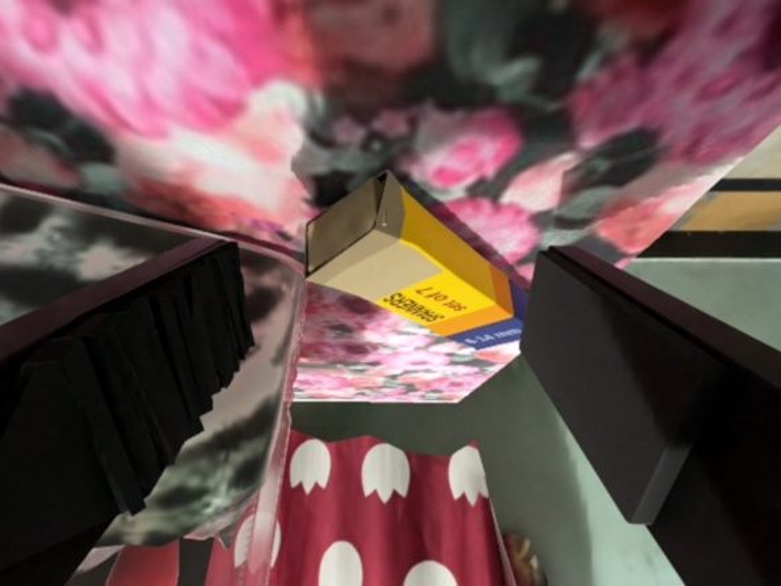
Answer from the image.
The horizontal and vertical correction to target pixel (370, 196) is 0 cm to the left and 2 cm up.
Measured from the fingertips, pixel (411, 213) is 3 cm away.
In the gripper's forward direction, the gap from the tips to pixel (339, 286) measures 3 cm.
